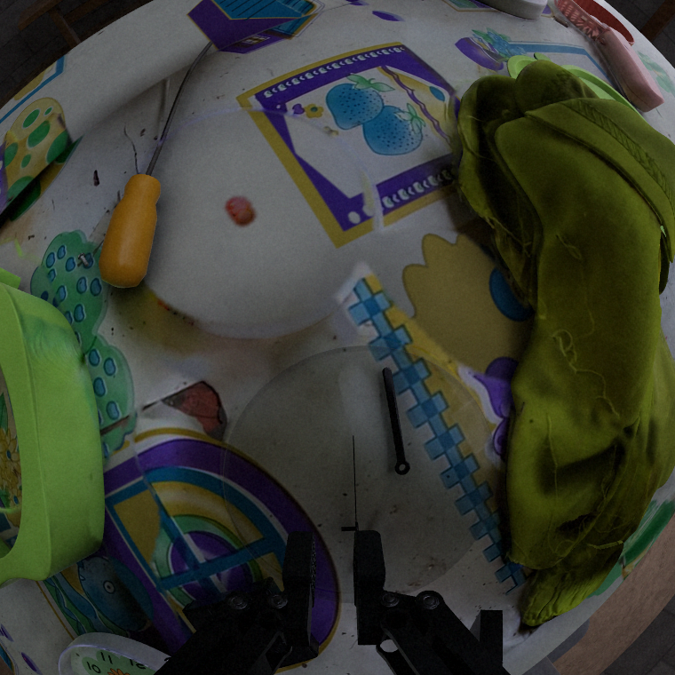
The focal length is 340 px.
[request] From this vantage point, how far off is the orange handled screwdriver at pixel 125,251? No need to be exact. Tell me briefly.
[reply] Maybe 5 in.
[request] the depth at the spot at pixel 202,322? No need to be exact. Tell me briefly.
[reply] The depth is 6 in.
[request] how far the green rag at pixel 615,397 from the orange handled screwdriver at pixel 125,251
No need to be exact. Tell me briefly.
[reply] They're about 9 in apart.
